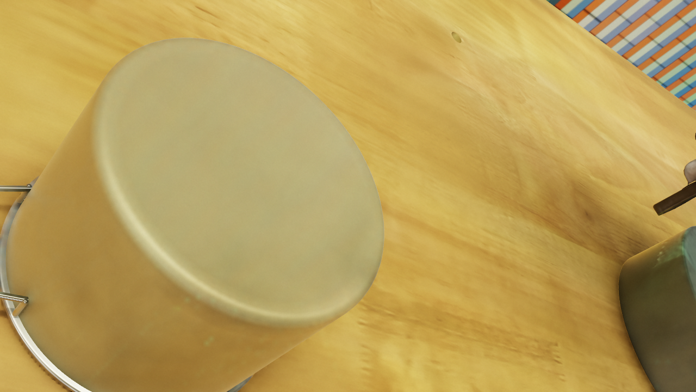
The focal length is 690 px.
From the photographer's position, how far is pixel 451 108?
16.55 inches

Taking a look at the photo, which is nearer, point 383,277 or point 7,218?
point 7,218

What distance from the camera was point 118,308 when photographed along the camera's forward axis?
16.6cm

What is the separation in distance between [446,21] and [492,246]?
0.614 feet

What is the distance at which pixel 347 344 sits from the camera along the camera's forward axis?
26.8 centimetres

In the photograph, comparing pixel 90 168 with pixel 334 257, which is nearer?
pixel 90 168

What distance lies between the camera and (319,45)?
364 millimetres

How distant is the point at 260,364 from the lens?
0.19 m

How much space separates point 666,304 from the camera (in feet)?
1.31

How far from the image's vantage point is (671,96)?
2.475 feet

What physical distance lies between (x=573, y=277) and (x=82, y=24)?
11.79 inches

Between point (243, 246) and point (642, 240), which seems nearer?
point (243, 246)

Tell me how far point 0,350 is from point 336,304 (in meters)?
0.09

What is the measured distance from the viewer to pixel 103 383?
0.19 meters

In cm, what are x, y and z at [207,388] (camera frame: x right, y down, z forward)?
(-4.0, 5.5, 19.6)

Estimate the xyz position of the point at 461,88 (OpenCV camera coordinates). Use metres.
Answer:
(0.073, -0.069, 0.443)

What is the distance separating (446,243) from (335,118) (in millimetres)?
144
